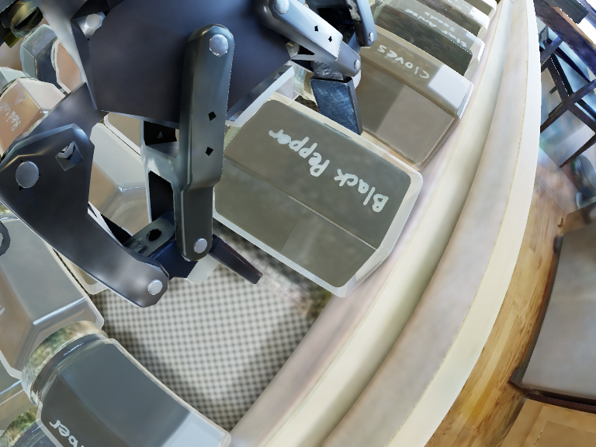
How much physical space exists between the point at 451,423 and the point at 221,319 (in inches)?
46.17

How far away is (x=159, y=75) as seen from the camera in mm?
54

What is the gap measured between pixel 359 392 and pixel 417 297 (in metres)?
0.038

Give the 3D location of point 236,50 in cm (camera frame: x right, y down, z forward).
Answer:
(-1.7, -4.8, 6.6)

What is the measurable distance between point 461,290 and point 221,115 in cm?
8.1

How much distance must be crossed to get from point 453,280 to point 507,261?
0.060 feet

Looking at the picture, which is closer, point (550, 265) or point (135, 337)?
point (135, 337)

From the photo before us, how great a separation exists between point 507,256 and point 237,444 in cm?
13.5

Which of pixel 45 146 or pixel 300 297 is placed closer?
pixel 45 146

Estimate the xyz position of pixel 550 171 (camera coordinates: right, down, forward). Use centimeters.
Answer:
(152.1, -31.1, 117.8)

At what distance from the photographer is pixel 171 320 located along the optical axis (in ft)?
0.500

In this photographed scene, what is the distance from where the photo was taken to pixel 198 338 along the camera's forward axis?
151 mm

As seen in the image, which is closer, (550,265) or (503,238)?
(503,238)

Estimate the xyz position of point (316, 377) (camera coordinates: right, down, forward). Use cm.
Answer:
(0.6, 5.2, 8.5)

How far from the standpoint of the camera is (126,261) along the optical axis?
62 millimetres

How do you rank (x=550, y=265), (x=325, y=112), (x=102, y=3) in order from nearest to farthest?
(x=102, y=3), (x=325, y=112), (x=550, y=265)

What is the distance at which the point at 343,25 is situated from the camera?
0.110 m

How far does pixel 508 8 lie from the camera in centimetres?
18.2

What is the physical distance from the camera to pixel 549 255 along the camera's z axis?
3.359ft

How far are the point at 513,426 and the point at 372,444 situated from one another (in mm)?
1499

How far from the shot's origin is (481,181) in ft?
0.319

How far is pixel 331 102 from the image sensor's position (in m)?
0.132

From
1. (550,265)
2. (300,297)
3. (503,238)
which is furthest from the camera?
(550,265)
